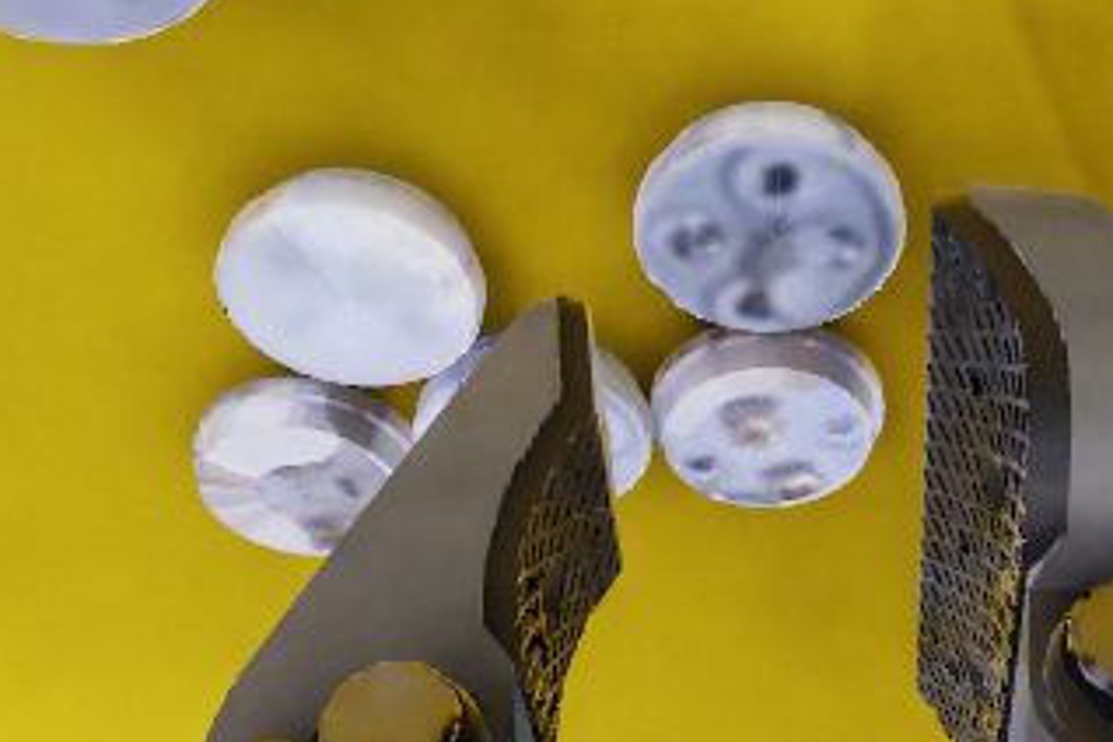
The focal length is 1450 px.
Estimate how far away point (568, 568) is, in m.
0.114
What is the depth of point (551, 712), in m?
0.111
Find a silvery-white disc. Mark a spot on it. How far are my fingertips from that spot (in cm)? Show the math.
Where the fingertips would meet: pixel (762, 311), depth ≈ 13.2 cm
Silvery-white disc: pixel (792, 187), depth ≈ 13.4 cm
Ahead = object depth - fingertip depth = 13.4 - 13.2 = 0.2 cm
Right of the fingertips ≈ 0.3 cm
Down from the fingertips ≈ -1.1 cm
Straight-line distance = sqrt(ahead^2 + right^2 + down^2) = sqrt(0.2^2 + 0.3^2 + (-1.1)^2) = 1.2 cm
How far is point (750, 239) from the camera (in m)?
0.138
